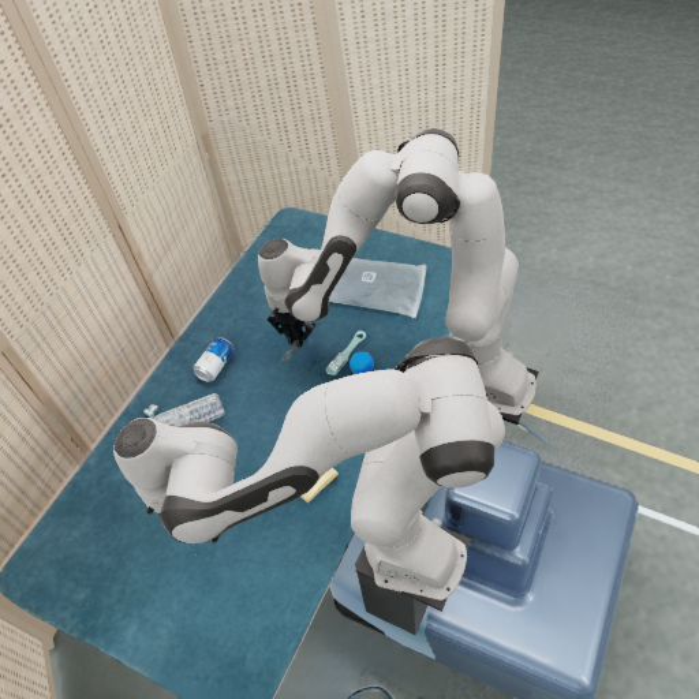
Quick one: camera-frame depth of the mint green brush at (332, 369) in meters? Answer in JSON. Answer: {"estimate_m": 1.84}
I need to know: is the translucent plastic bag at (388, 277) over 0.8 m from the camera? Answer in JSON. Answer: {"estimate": true}
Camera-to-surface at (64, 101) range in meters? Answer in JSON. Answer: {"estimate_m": 1.72}
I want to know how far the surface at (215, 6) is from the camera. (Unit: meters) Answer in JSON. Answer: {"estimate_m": 2.01}
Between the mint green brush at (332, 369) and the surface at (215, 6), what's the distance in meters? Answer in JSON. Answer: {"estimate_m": 1.13}
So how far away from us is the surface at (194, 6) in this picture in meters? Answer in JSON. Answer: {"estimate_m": 2.00}
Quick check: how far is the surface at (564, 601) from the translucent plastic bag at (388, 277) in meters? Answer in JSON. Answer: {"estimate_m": 1.00}
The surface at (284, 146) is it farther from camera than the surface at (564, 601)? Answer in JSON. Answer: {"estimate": true}
